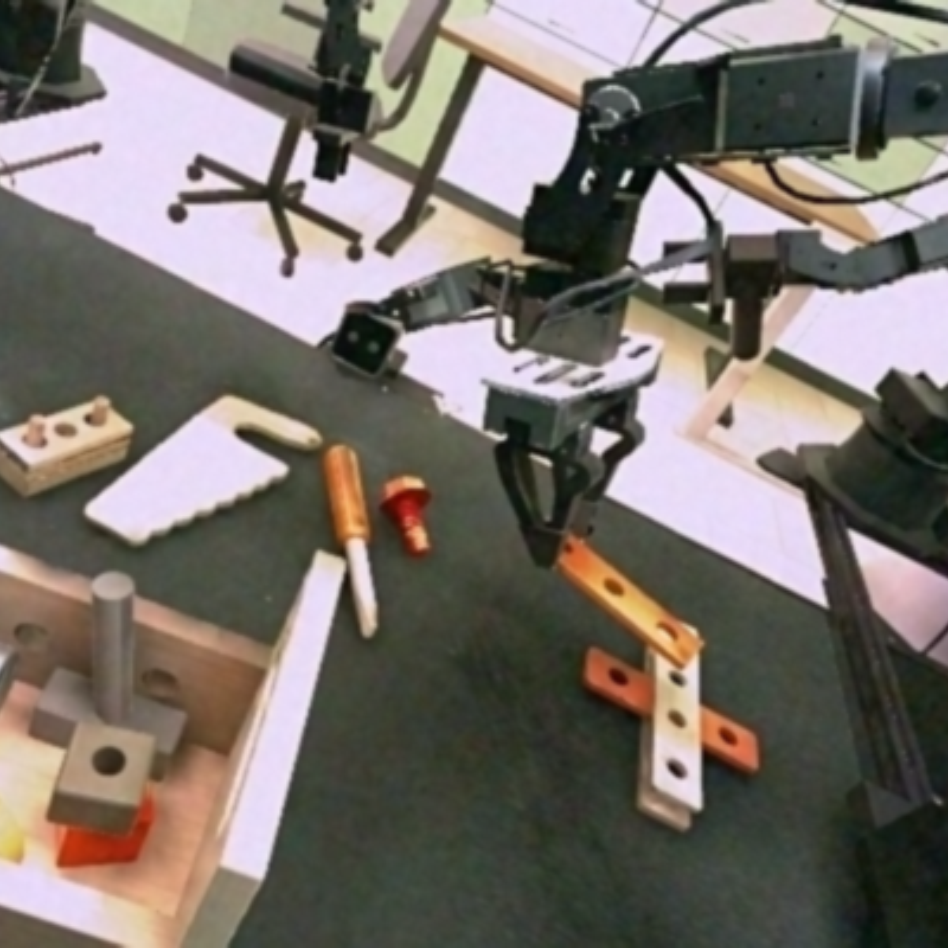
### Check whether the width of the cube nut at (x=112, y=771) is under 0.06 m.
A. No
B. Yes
B

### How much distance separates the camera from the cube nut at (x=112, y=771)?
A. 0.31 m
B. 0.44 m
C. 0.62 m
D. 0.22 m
A

